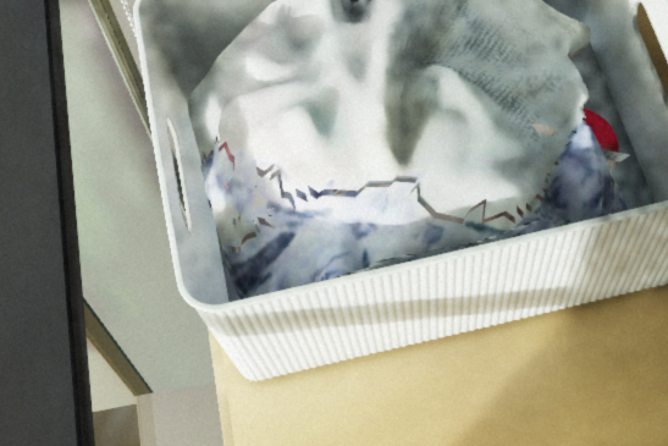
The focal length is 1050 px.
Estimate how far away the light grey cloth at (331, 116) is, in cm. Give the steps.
True size ≈ 30.0 cm
Edges: (195, 138), (581, 78)
Size in pixels = √((581 − 195)² + (138 − 78)²) = 391 px
Depth = focal length × true size ÷ size in pixels = 1050 × 30.0 ÷ 391 = 80.6 cm
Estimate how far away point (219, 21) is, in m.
0.861
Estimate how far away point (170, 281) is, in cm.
132.3
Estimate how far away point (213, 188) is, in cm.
81.1
